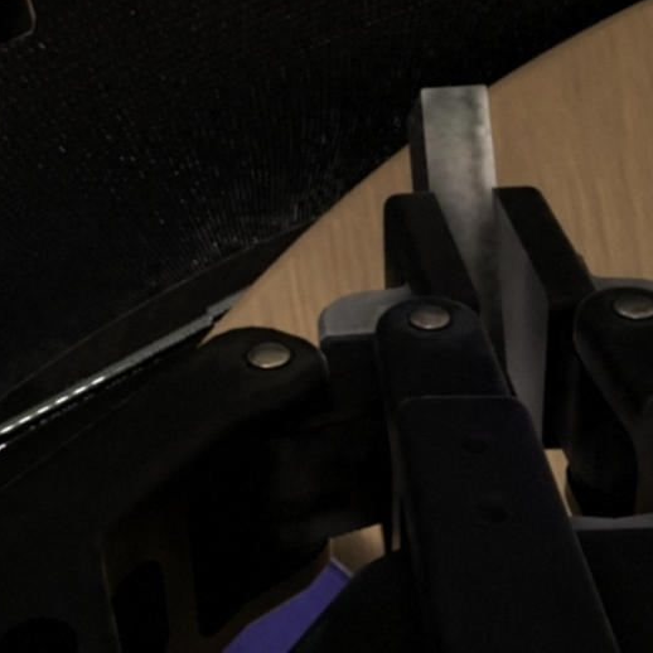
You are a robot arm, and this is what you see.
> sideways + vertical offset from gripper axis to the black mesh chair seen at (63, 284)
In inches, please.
left 4.3 inches, down 5.8 inches
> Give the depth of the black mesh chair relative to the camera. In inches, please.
roughly 18.9 inches
